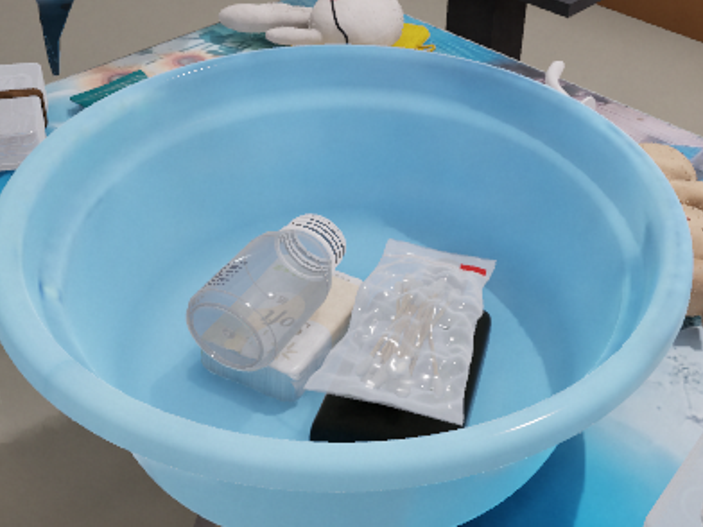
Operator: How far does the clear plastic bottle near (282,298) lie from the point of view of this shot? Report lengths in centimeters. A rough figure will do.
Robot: 38cm
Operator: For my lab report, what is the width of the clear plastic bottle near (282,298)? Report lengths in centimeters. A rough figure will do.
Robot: 4cm
